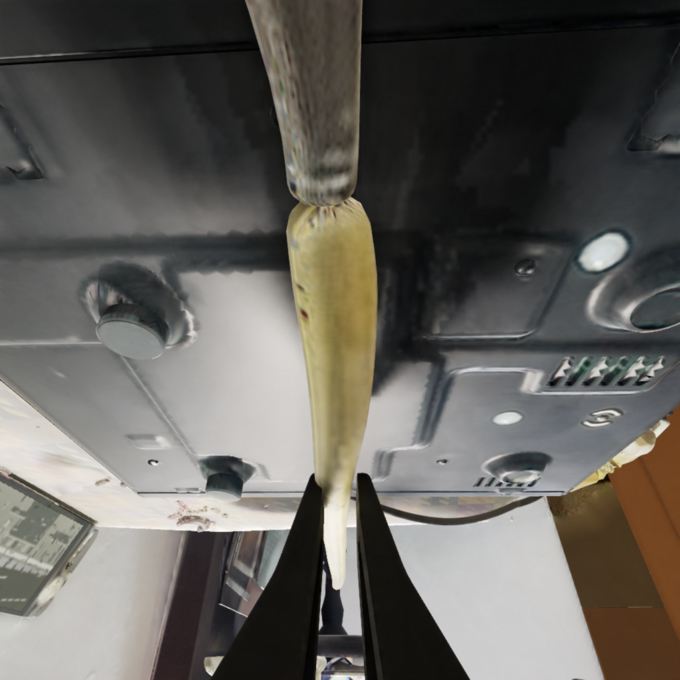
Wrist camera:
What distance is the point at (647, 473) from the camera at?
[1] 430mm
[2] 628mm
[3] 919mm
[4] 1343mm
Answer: [3] 919mm
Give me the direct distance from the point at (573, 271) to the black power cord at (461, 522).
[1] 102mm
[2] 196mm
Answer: [2] 196mm
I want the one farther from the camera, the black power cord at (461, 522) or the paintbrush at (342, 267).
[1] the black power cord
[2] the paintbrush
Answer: [1] the black power cord
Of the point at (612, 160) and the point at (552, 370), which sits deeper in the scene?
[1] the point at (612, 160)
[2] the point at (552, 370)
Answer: [2] the point at (552, 370)
